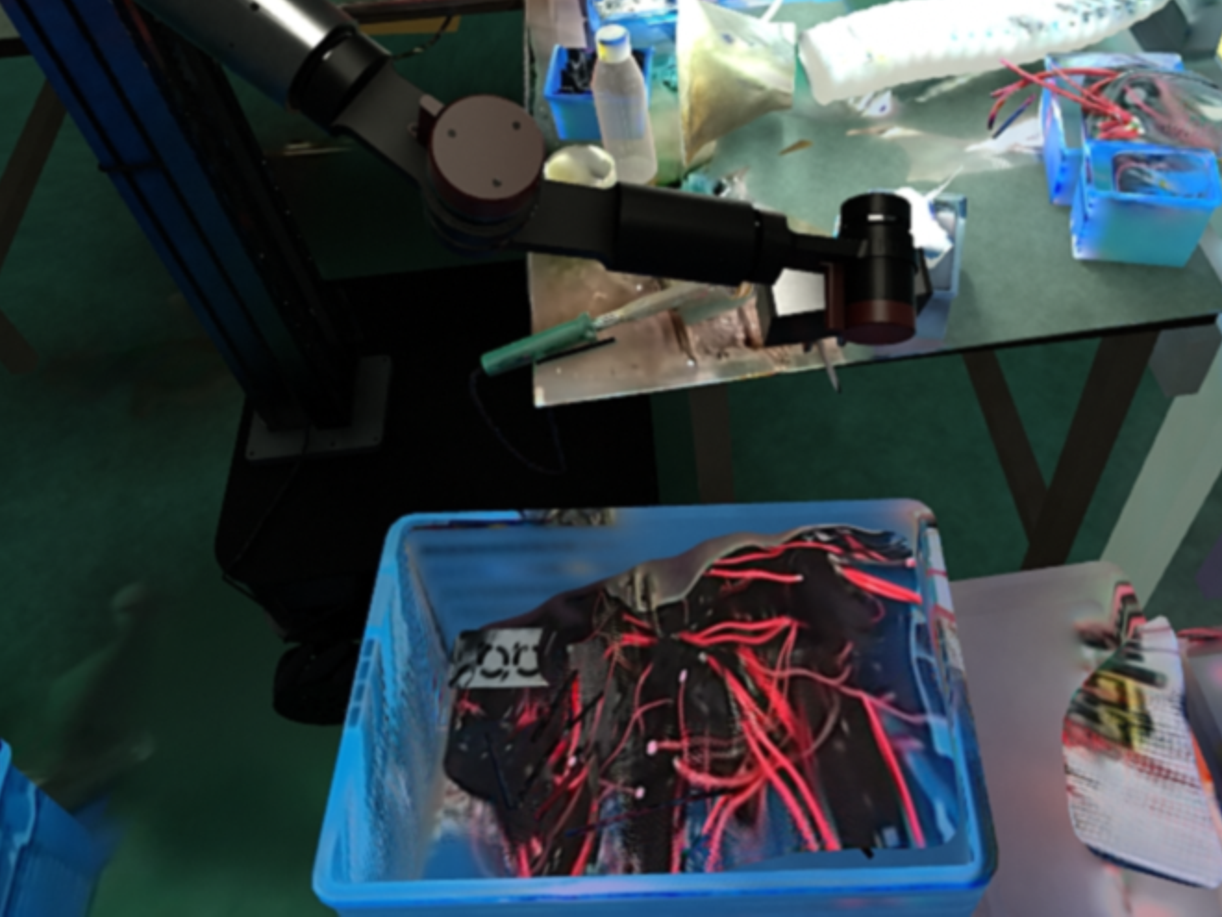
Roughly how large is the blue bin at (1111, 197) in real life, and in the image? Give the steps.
Physical size ≈ 14.0 cm
Edges: (1074, 198), (1214, 209)
Size in pixels = sqrt((1214 - 1074)^2 + (209 - 198)^2) = 140 px
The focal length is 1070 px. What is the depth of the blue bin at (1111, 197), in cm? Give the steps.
Depth = focal length * physical size / size in pixels = 1070 * 14.0 / 140 = 107.0 cm
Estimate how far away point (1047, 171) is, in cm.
122.2
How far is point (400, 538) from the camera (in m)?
1.154
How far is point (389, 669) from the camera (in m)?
1.099
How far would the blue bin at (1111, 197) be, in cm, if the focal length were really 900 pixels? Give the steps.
Depth = focal length * physical size / size in pixels = 900 * 14.0 / 140 = 90.0 cm
